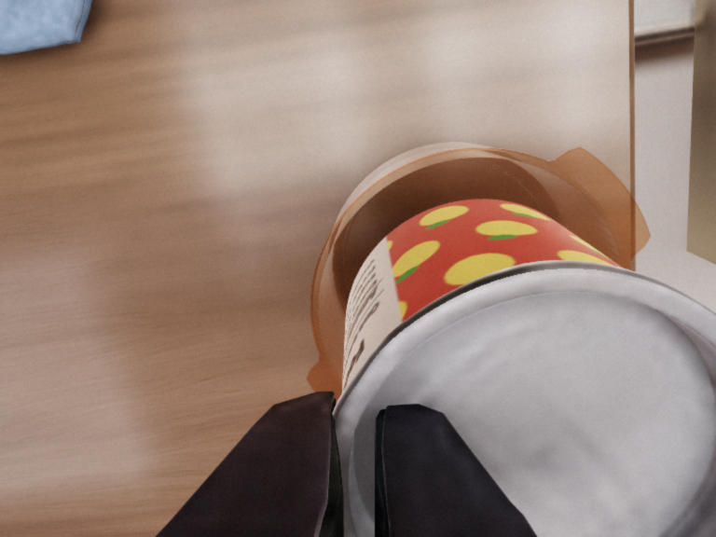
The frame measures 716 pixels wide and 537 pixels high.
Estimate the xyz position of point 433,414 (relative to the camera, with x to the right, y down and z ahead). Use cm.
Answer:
(1.1, 2.2, 8.1)

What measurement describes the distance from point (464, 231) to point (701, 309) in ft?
0.13

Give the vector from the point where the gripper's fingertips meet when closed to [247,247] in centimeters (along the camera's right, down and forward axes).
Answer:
(-3.6, -3.6, 9.2)

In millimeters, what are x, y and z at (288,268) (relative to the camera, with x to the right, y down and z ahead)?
(-23, 0, 182)

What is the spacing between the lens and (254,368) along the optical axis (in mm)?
194

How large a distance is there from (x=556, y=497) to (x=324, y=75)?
0.416 ft

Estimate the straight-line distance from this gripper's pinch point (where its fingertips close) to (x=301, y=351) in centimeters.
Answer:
10.7

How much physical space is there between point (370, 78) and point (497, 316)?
0.345 ft

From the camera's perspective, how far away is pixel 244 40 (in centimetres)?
15.8

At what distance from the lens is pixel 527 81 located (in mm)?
162

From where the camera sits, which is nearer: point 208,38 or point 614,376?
point 614,376

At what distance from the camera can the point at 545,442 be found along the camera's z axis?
86mm

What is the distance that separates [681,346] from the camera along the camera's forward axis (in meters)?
0.08

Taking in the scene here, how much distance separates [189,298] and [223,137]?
56 millimetres

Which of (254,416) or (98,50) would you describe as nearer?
(98,50)

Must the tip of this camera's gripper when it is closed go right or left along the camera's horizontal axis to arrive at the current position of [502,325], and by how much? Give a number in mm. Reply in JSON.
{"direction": "right", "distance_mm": 21}

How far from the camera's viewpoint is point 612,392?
0.272 ft

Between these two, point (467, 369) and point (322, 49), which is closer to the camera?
point (467, 369)

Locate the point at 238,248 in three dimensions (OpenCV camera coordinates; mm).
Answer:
(-40, -7, 179)

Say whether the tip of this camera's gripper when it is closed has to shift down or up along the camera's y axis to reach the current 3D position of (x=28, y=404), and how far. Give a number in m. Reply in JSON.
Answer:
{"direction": "down", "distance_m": 0.021}

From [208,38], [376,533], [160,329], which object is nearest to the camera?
[376,533]

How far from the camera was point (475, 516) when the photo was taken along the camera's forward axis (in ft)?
0.19

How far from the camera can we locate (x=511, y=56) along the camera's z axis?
0.16 m

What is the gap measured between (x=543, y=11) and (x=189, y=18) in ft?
0.33

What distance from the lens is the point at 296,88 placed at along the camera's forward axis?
0.533 feet

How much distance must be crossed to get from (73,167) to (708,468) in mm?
180

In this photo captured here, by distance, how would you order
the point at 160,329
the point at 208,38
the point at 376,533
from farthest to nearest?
the point at 160,329
the point at 208,38
the point at 376,533
